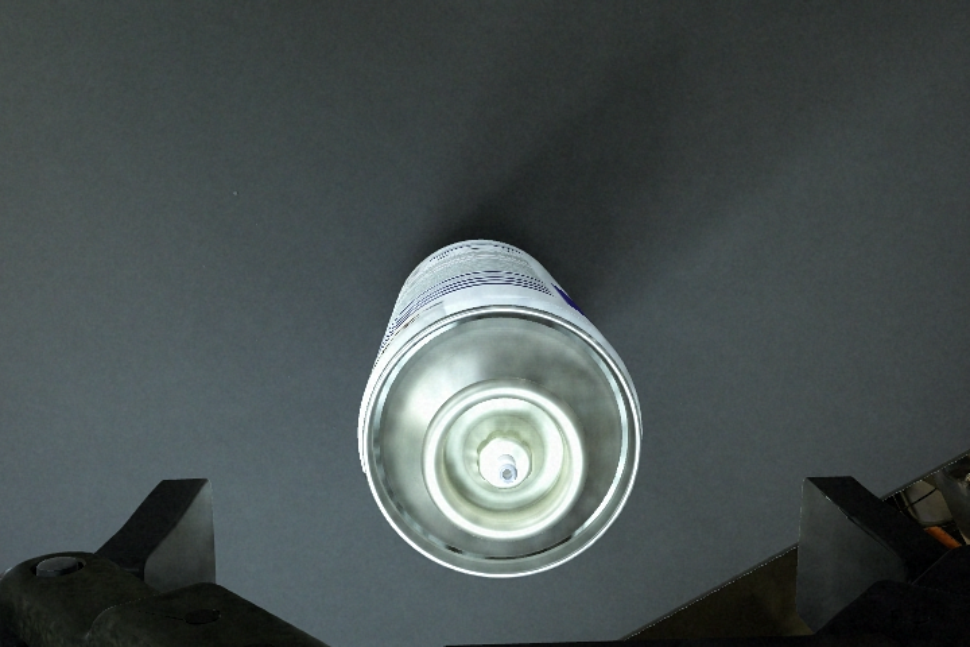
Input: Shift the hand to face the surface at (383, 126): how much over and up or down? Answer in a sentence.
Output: Pointing the fingers straight at the surface at (383, 126) calls for a shift of 1.3in to the left and 2.8in up.
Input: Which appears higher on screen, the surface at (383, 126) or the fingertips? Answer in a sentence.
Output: In the photo, the surface at (383, 126) appears higher than the fingertips.
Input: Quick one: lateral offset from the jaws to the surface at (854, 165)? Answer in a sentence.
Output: The TCP must translate sideways to align with the surface at (854, 165), by 5.2in to the right.
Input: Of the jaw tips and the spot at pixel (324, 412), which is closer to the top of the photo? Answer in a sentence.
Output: The spot at pixel (324, 412) is nearer the top of the photo than the jaw tips.
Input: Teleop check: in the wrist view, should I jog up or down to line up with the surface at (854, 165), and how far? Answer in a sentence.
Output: On the wrist cam picture, the surface at (854, 165) is away from where the fingers aim, vertically, by 2.2in up.
